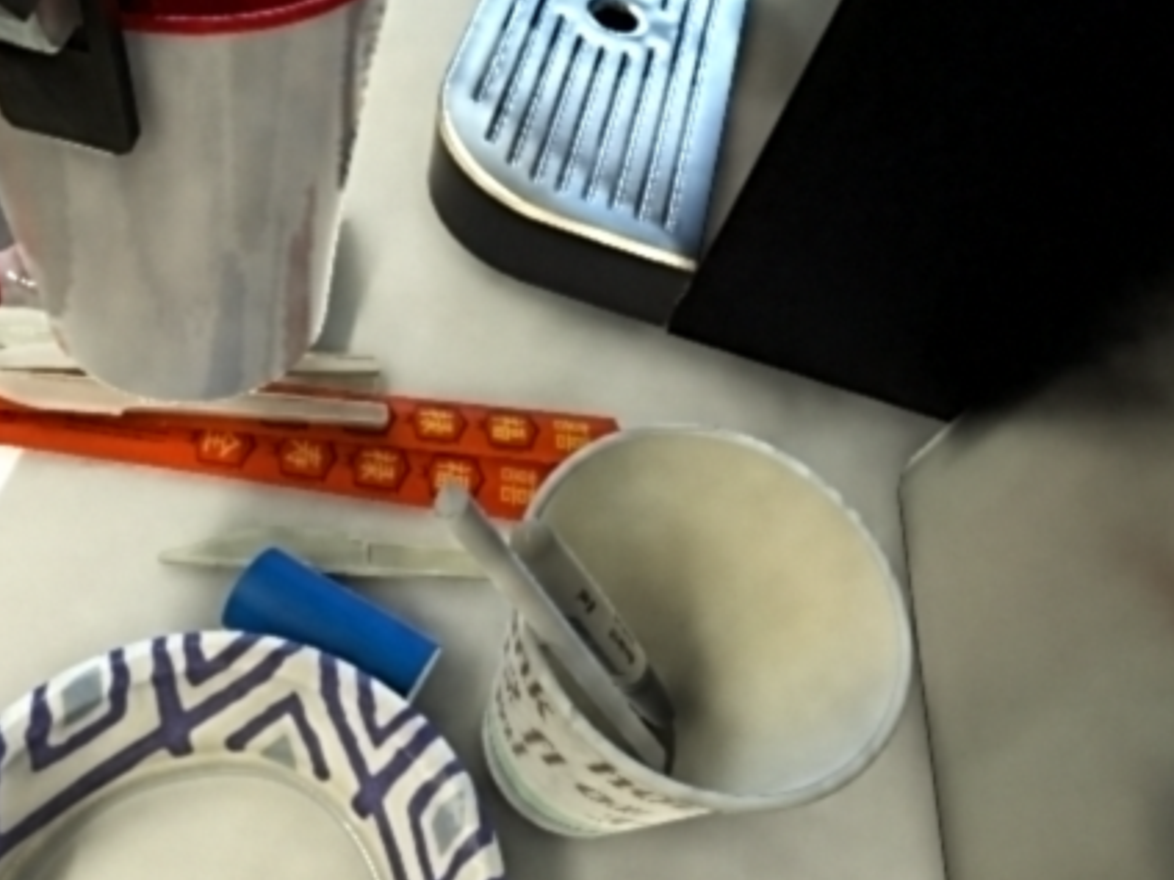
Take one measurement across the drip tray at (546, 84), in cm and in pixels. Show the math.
Actual size ≈ 11.9 cm
Edges: (446, 72), (716, 160)
Size in the image = √((716 − 446)² + (160 − 72)²) = 284 px
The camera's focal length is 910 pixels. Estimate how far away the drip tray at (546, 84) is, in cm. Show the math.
Distance from the camera = focal length × actual size / size in the image = 910 × 11.9 / 284 = 38.1 cm
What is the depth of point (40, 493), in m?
0.30
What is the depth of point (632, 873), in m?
0.28
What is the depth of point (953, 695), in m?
0.30
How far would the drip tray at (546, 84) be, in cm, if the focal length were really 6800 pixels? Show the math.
Distance from the camera = focal length × actual size / size in the image = 6800 × 11.9 / 284 = 284.9 cm
